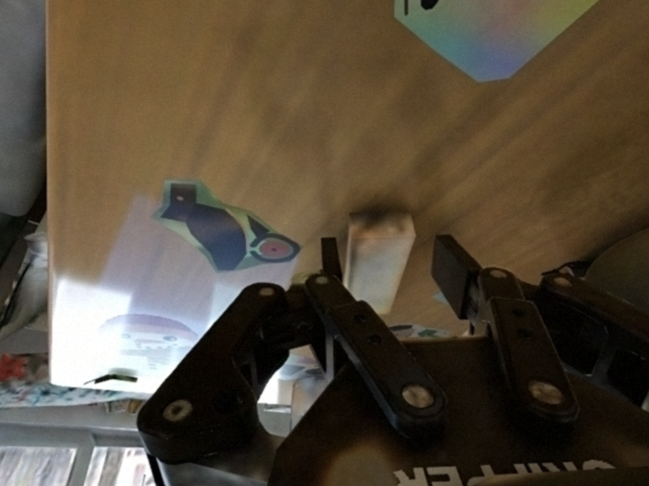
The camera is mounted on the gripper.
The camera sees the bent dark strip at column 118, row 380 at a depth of 0.316m.
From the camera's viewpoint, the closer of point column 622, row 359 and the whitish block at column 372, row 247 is point column 622, row 359.
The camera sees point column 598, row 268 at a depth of 0.177m.
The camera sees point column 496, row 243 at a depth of 0.179m.
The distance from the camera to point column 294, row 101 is 0.111m.
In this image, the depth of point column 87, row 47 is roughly 0.095m.
